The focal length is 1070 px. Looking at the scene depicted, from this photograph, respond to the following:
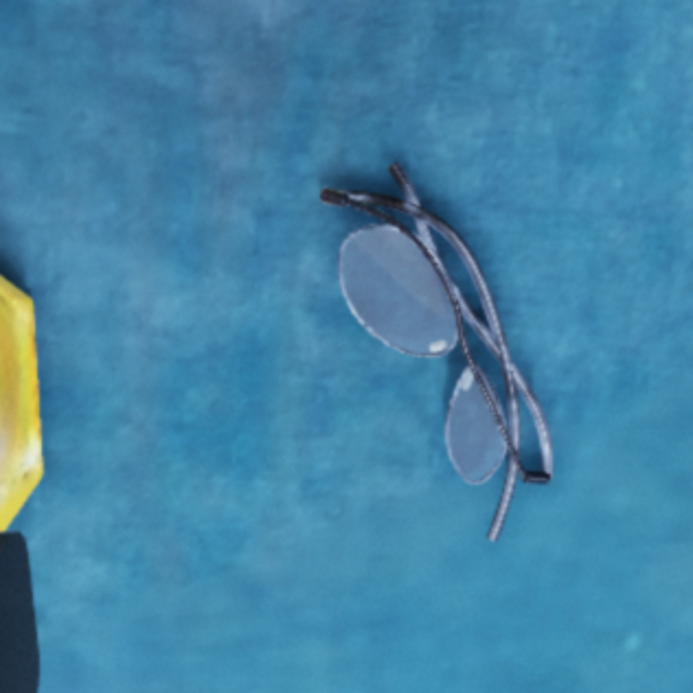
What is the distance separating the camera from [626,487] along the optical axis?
381 millimetres

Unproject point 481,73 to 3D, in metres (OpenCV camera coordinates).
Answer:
(0.042, -0.086, 0.340)

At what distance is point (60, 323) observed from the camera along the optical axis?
14.23 inches

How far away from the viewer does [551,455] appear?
0.372 meters

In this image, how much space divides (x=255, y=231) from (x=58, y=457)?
0.354 ft

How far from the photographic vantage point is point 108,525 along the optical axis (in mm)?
383

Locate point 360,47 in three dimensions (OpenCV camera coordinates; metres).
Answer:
(0.004, -0.093, 0.337)

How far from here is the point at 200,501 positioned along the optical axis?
38.1 cm

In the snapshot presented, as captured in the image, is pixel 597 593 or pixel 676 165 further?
pixel 597 593

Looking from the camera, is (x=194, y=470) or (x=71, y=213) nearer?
(x=71, y=213)

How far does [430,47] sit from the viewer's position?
13.30 inches

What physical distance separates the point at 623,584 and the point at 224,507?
150 millimetres

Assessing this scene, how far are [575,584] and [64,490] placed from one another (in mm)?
190

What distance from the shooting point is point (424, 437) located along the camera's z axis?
0.375m

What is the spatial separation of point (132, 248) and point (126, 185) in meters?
0.021

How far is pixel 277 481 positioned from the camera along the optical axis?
379mm

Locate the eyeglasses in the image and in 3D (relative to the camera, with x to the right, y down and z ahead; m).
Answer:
(387, 259), at (0.013, -0.027, 0.342)

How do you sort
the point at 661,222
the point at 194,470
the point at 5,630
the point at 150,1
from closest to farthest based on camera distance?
the point at 5,630, the point at 150,1, the point at 661,222, the point at 194,470
